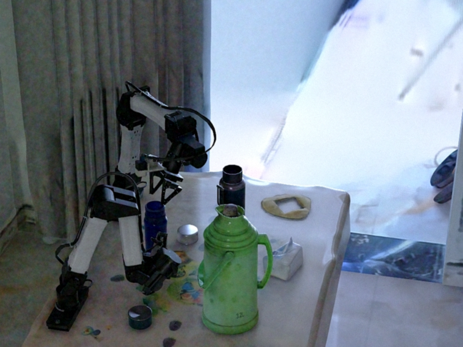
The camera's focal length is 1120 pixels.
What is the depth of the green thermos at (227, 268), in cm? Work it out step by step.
True span ~ 21.6 cm
Endpoints: (199, 265), (270, 275)
Span in the image = sqrt((270 - 199)**2 + (275 - 265)**2) = 72 px
Distance = focal length * true span / span in the image = 1120 * 21.6 / 72 = 336.0 cm
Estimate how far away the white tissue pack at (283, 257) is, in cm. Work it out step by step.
True span ~ 9.3 cm
Endpoints: (275, 250), (296, 270)
Span in the image = sqrt((296 - 275)**2 + (270 - 250)**2) = 29 px
Distance = focal length * true span / span in the image = 1120 * 9.3 / 29 = 359.2 cm
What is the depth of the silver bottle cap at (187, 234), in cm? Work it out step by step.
True span ~ 6.8 cm
Endpoints: (177, 234), (197, 234)
Span in the image = 197 - 177 = 20 px
Distance = focal length * true span / span in the image = 1120 * 6.8 / 20 = 380.8 cm
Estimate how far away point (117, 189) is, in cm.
320.6
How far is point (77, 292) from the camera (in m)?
3.39
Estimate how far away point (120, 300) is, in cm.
340.0
